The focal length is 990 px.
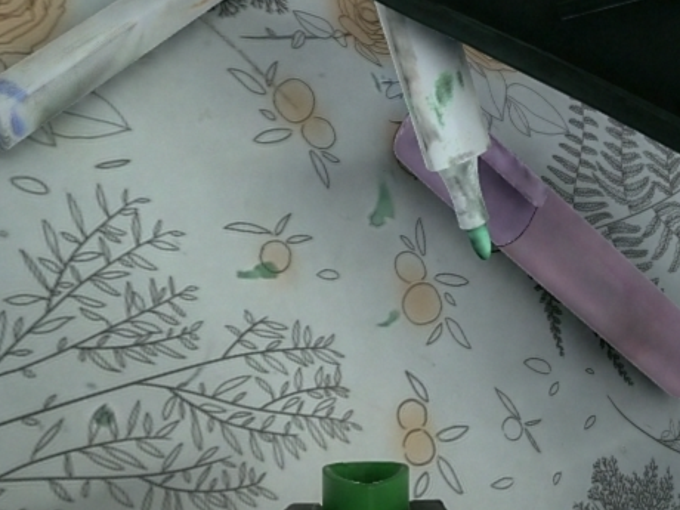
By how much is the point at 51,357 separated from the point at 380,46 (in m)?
0.124

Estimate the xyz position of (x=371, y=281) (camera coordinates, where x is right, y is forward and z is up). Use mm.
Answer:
(8, 247, -7)

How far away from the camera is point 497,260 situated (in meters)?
0.272

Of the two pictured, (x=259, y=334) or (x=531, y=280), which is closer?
(x=259, y=334)

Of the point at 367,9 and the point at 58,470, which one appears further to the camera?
the point at 367,9

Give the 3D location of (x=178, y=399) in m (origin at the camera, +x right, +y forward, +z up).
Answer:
(-0.034, 0.212, -0.031)

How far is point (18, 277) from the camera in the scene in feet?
0.660

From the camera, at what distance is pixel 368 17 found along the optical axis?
0.886 feet

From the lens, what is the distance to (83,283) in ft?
0.682

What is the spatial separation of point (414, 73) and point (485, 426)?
11.7 cm

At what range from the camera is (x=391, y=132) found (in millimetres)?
263

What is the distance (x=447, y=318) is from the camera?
0.257m

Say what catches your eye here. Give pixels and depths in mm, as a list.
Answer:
- white pen (425, 83): 170 mm
- pink highlighter pen (611, 281): 272 mm

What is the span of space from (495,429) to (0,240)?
13.1cm

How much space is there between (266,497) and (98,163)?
8.1 cm

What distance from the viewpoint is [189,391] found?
214 mm

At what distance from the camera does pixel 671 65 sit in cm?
15.6

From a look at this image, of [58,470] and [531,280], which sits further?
[531,280]
